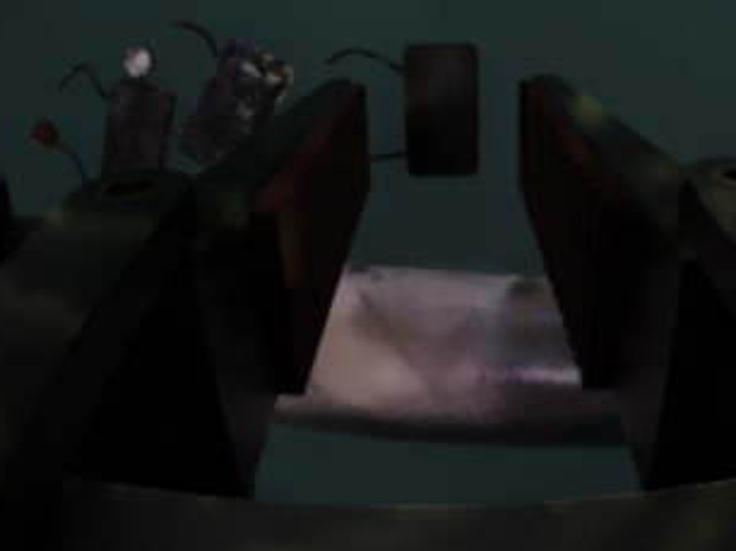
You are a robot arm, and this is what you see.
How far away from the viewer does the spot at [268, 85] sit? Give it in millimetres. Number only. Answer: 140
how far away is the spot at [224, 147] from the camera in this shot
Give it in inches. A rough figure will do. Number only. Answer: 6
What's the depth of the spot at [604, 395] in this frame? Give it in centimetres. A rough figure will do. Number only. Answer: 12
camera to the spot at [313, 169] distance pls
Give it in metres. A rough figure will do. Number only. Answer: 0.08
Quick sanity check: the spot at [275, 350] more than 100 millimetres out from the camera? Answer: Nope
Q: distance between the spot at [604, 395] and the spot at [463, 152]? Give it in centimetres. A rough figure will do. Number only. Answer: 6
